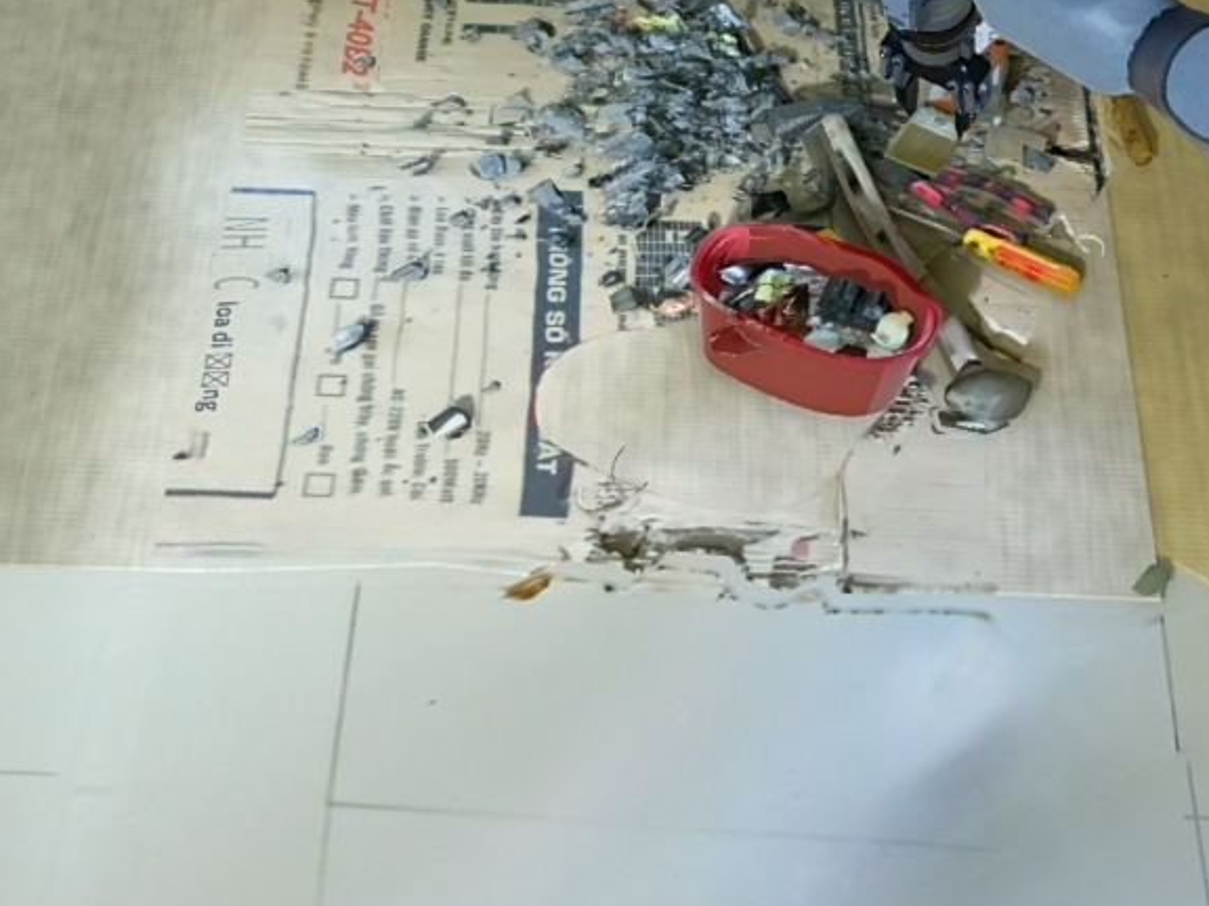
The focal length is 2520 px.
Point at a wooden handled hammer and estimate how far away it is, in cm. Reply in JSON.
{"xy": [804, 118], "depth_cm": 231.0}
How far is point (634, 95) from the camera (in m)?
2.35
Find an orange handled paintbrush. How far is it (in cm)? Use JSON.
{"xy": [928, 120], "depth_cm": 219.2}
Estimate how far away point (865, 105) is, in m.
2.34
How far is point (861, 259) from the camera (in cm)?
212.1
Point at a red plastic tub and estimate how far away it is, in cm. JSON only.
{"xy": [834, 393], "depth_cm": 207.8}
